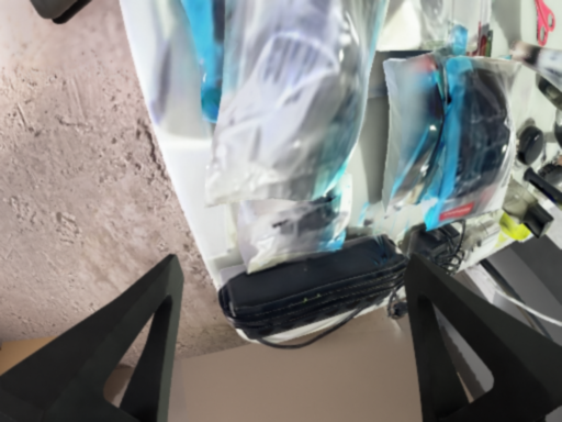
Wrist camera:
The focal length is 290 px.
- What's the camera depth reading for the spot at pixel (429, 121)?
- ~186 mm
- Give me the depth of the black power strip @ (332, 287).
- ~251 mm
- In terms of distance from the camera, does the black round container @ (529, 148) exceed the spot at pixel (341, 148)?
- Yep
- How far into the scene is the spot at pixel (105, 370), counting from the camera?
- ~52 mm
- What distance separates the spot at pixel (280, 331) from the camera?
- ~292 mm
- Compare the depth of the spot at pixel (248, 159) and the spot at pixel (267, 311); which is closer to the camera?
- The spot at pixel (248, 159)
